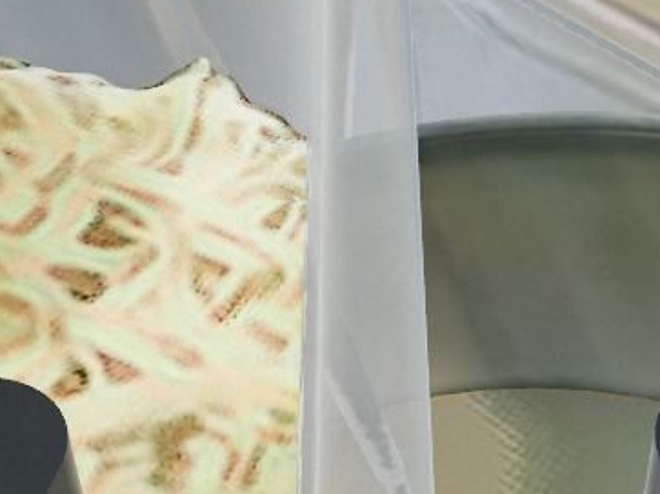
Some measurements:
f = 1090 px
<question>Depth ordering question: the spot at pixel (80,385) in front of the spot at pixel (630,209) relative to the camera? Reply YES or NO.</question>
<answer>YES</answer>
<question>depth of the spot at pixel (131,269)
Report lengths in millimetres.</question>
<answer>The camera is 197mm from the spot at pixel (131,269).</answer>
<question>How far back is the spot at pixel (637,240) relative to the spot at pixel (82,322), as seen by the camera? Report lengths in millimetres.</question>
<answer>138mm, approximately.</answer>
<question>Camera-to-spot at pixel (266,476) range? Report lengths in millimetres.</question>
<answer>Maybe 176mm.</answer>
